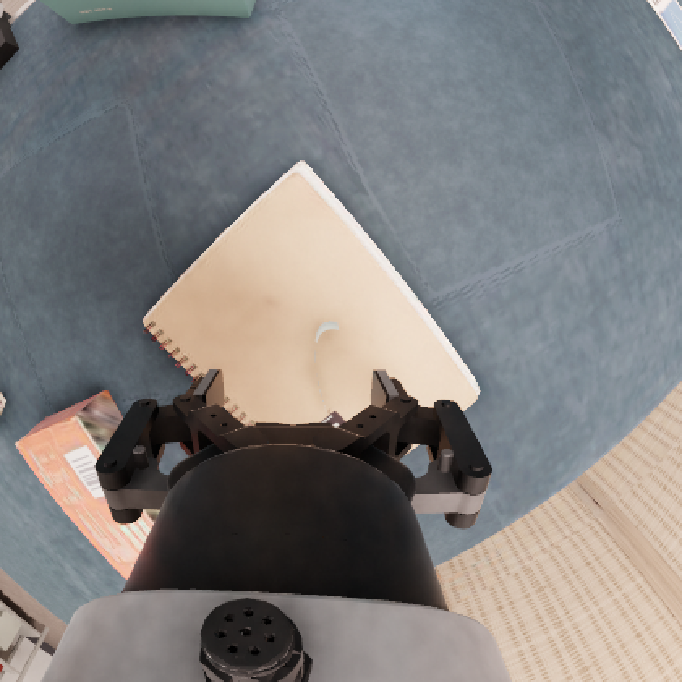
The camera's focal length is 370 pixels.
Prompt: If the end effector should aim straight at the point at <217, 290>, what in-plane move is needed (cm)?
Response: 5.3 to the left, then 4.8 up

Prompt: If the end effector should aim straight at the point at <73, 13>, what in-plane move is needed (cm)?
Response: 17.7 to the left, then 27.9 up

Prompt: If the end effector should aim straight at the point at <274, 316>, what in-plane move is needed (cm)?
Response: 1.6 to the left, then 3.0 up

Prompt: How much farther forward along the approach axis is the point at <73, 13> than the fingertips (cm)? Leave out the unit.
Response: 3.0

Prompt: What's the remaining forward stroke to the point at <217, 290> (cm)? Leave out the unit.
Response: 3.7

